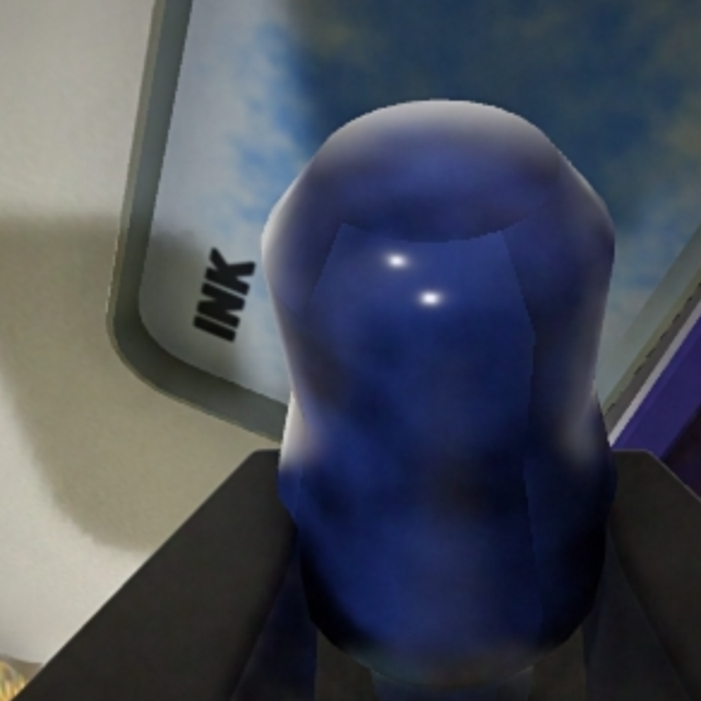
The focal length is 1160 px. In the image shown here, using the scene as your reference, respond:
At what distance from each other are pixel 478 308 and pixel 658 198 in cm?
8.8

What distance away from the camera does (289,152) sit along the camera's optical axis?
0.477 ft

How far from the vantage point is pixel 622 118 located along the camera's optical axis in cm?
12.8

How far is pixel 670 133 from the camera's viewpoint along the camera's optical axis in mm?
128

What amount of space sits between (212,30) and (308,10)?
0.01m

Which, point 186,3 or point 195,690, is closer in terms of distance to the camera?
point 195,690

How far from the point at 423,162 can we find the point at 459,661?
0.096 ft

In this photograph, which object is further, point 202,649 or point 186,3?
point 186,3

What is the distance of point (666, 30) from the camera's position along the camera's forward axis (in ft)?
0.39

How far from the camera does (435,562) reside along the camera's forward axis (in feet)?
0.20

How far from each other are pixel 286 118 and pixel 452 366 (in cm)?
9.4

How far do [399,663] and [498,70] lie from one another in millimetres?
79

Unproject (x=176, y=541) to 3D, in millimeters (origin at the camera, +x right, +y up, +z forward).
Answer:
(-10, -11, 66)

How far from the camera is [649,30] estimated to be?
12.1 cm

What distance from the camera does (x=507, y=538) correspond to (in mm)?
62

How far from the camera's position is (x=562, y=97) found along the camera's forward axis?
129 millimetres

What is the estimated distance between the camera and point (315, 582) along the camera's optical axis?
67mm

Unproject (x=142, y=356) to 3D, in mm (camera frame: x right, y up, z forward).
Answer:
(-31, -1, 175)

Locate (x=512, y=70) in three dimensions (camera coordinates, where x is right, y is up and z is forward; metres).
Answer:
(0.018, 0.030, 0.129)
